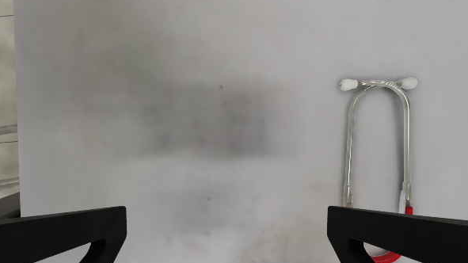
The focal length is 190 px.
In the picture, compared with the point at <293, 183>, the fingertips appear lower.
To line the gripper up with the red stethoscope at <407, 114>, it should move 6.8 inches right and 1.9 inches up.
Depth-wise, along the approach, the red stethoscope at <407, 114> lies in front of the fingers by 3.9 inches.
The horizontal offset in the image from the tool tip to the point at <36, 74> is 7.6 inches left.
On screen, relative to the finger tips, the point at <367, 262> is lower.
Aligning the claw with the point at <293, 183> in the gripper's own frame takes 2.7 inches right and 0.9 inches down.
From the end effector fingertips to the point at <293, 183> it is 5.3 inches.
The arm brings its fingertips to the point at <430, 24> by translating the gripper 8.0 inches right, 5.4 inches up and 4.4 inches forward.
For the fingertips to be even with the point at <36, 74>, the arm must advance 4.4 inches.
